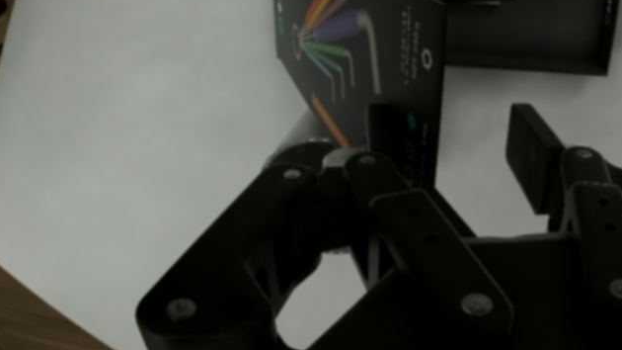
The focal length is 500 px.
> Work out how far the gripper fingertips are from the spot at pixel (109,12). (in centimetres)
35.4 cm.
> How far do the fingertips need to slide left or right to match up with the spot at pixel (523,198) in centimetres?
Right by 11.8 cm.
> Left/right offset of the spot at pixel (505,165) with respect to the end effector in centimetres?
Right by 9.6 cm.
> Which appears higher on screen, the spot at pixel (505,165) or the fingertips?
The fingertips.
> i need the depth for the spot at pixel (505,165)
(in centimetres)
40.9 cm.
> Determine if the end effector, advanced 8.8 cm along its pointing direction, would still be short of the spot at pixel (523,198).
Yep.
